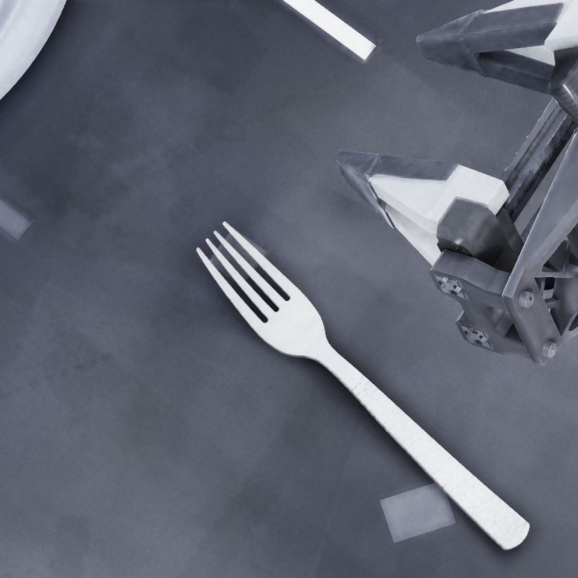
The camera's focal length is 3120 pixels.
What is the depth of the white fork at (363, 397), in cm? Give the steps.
Real span ≈ 18.5 cm
Endpoints: (205, 239), (514, 547)
Apparent span = √((514 − 205)² + (547 − 239)²) = 436 px
Depth = focal length × real span ÷ apparent span = 3120 × 18.5 ÷ 436 = 132.4 cm
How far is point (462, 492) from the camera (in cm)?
132.6
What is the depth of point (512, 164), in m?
1.09
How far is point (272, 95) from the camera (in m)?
1.37
